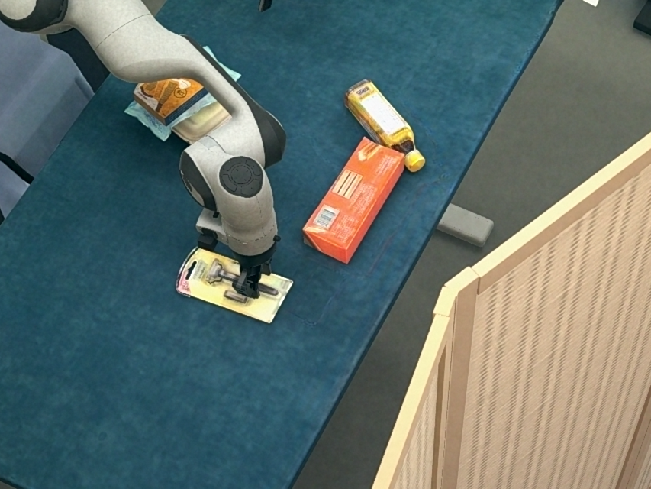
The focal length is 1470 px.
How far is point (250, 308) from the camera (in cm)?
258.7
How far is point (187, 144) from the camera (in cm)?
277.3
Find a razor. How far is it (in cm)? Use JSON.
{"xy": [215, 283], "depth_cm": 261.2}
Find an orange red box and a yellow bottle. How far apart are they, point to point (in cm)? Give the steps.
Orange red box: at (378, 171), depth ~ 267.6 cm
Yellow bottle: at (364, 92), depth ~ 275.7 cm
Difference across the image ~ 15.5 cm
Depth difference = 275.7 - 267.6 = 8.1 cm
Distance = sqrt(difference across the image**2 + depth difference**2) = sqrt(15.5**2 + 8.1**2) = 17.5 cm
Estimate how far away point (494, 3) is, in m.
2.940
